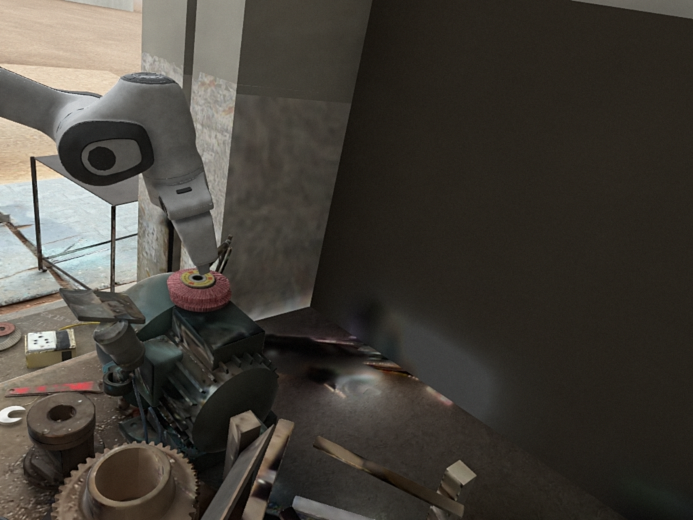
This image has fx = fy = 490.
Q: Is the small yellow disc at (184, 277) less than 40 cm from the camera? Reply YES or NO.
A: NO
Q: Give the range difference of pixel (109, 193) relative to the pink flap disc at (220, 290).
A: Roughly 47.2 cm farther from the camera.
Q: Which one is more distant from the lens: the round metal collar at (72, 403) or pixel (418, 491)?
A: The round metal collar at (72, 403) is further away.
Q: Find the depth of pixel (670, 454).
A: That's 82.2 cm.
Q: How far from the camera would you say pixel (525, 302) is?
A: Its depth is about 92.6 cm.
